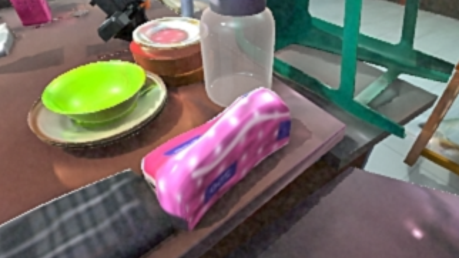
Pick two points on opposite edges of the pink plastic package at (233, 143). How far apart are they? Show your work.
True span: about 19.8 cm
Edge pixels: (158, 200), (284, 105)
Apparent span = sqrt((284 - 158)^2 + (200 - 105)^2) = 158 px
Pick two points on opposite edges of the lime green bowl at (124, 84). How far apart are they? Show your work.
True span: about 14.5 cm
Edge pixels: (44, 91), (139, 91)
Apparent span = 139 - 44 = 95 px
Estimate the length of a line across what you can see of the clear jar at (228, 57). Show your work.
True span: about 11.9 cm
Edge pixels: (202, 57), (273, 57)
Apparent span = 273 - 202 = 71 px
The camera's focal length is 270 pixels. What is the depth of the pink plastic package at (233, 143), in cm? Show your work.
Distance from the camera = focal length * true span / apparent span = 270 * 19.8 / 158 = 33.8 cm
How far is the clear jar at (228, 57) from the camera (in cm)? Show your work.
Distance from the camera = focal length * true span / apparent span = 270 * 11.9 / 71 = 45.3 cm
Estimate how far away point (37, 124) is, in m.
0.40
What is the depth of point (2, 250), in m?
0.28
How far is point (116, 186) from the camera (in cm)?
33.9
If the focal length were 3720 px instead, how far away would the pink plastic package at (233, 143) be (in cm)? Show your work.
Distance from the camera = focal length * true span / apparent span = 3720 * 19.8 / 158 = 466.2 cm
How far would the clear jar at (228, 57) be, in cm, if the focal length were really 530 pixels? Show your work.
Distance from the camera = focal length * true span / apparent span = 530 * 11.9 / 71 = 88.8 cm
